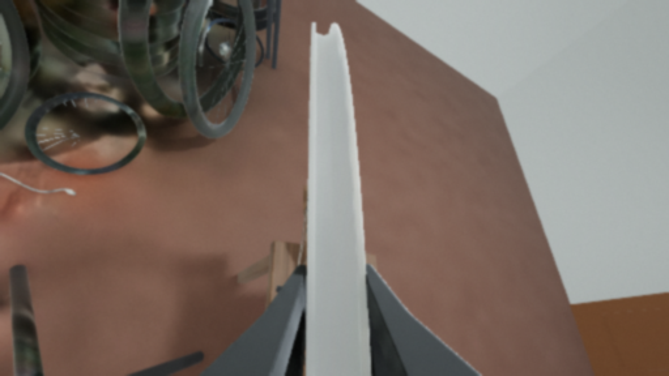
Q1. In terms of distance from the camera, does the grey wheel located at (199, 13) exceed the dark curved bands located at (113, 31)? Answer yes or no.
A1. no

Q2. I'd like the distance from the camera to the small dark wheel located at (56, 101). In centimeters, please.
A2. Close to 92.5 cm.

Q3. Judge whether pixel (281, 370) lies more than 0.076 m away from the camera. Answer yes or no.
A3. no

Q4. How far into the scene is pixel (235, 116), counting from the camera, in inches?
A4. 48.5 in or so.

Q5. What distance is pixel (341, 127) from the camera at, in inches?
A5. 5.2 in or so.

